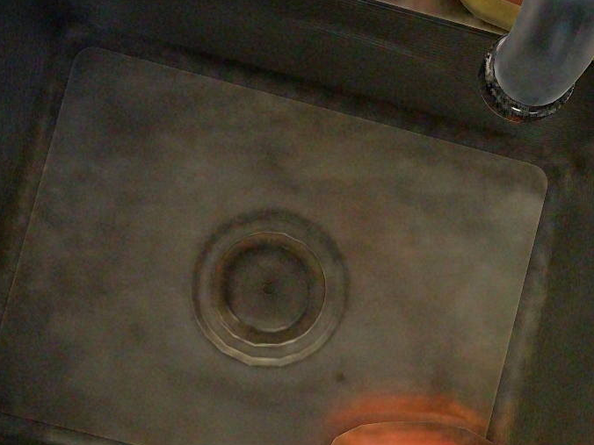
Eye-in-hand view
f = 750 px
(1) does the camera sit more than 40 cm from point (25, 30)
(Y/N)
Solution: Y
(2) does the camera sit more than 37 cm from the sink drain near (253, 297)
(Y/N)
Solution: Y
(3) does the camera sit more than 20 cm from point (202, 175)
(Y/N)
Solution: Y
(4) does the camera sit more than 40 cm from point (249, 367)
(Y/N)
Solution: Y
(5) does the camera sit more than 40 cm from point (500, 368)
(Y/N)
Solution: Y
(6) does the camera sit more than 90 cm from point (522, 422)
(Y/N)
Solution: N
